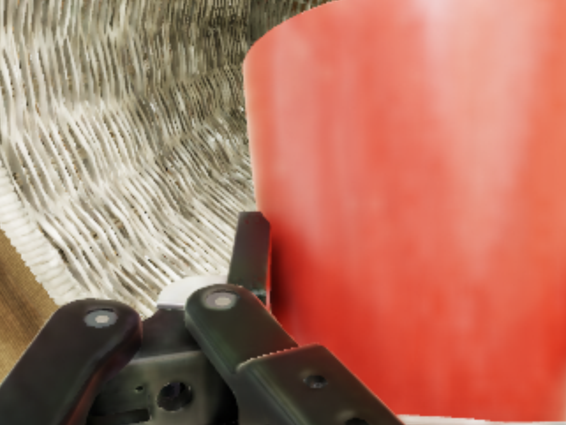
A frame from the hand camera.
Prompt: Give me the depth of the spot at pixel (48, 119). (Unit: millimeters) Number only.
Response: 272

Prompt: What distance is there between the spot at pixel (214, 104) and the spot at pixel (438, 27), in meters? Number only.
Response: 0.292

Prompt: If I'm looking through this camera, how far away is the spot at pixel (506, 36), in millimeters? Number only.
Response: 132

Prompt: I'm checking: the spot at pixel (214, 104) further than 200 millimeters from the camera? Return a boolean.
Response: True

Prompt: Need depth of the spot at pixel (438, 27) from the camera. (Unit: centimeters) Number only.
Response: 13.0

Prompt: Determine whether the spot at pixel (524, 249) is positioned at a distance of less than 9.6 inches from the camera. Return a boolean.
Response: True

